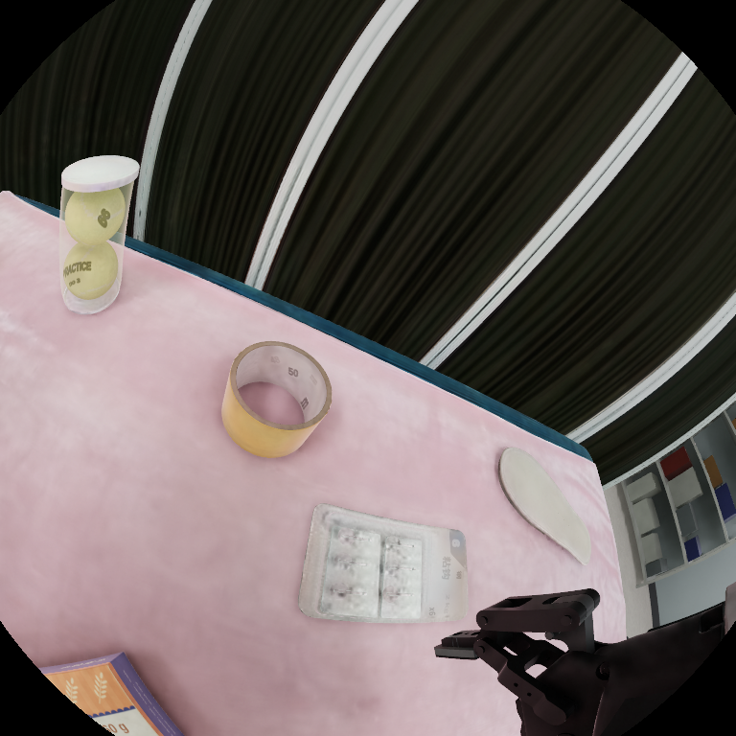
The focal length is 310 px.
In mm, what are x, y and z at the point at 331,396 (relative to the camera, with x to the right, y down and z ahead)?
(-30, 23, 250)

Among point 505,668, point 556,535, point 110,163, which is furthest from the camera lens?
point 556,535

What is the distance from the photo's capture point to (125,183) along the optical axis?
0.17m

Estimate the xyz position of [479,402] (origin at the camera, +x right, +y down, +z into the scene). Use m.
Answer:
(0.177, 0.054, 0.463)

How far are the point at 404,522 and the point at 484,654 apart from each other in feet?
0.56

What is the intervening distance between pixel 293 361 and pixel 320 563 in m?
0.17

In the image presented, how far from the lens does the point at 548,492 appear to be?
393mm

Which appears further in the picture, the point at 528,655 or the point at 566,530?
the point at 566,530

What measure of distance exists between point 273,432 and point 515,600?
19.0 centimetres

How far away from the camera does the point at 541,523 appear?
13.50 inches

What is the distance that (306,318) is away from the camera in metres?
0.38

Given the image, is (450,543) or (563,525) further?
(563,525)

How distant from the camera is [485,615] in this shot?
0.11 m

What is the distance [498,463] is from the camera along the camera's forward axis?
1.285ft

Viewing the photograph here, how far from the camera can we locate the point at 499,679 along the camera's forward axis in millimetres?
82

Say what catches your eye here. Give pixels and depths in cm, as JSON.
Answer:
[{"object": "yellow tape roll", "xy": [278, 358], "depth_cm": 26.9}, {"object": "shoe insole", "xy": [530, 494], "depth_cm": 36.9}, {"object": "clear tennis ball canister", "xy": [90, 254], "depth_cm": 18.3}]

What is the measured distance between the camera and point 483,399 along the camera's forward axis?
0.47 meters

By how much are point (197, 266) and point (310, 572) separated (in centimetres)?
36.8
